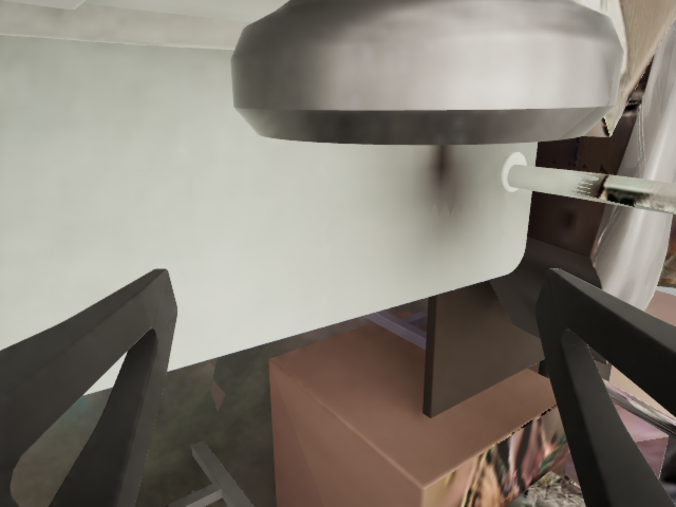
Prompt: Checking: how far is the spot at (577, 377) from the spot at (376, 8)? [centimeters] No need to be exact. Leave out the unit.
Response: 8

Prompt: The spot at (387, 42) or the spot at (577, 377), farther from camera?
Response: spot at (577, 377)

Prompt: Calculate the distance from the spot at (450, 114) to the spot at (14, 375). [centimeters] No need to be exact. Leave out the unit.
Response: 7

Prompt: Length of the straight line joining the spot at (387, 42) and the spot at (611, 316)? [centimeters] No need to be exact. Leave out the unit.
Response: 6

Prompt: Is the spot at (25, 423) in front of the spot at (611, 316), as seen from the camera?
Response: yes

Prompt: Find the distance between the spot at (450, 114) and the camera. [centimeters] No need to be exact. Leave out the unit.
Response: 8

Prompt: Depth reading at the spot at (14, 375)? [centimeters] No need to be exact. Leave out the unit.
Response: 7

